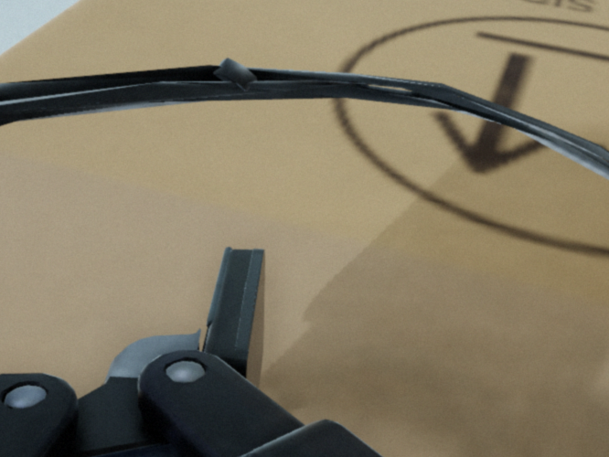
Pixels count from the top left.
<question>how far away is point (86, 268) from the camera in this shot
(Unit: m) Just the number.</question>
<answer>0.188</answer>
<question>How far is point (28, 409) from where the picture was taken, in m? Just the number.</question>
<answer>0.105</answer>
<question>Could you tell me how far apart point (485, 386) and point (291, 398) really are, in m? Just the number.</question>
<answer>0.036</answer>
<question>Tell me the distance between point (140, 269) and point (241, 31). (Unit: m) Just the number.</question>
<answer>0.115</answer>
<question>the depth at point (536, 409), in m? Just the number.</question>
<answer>0.161</answer>
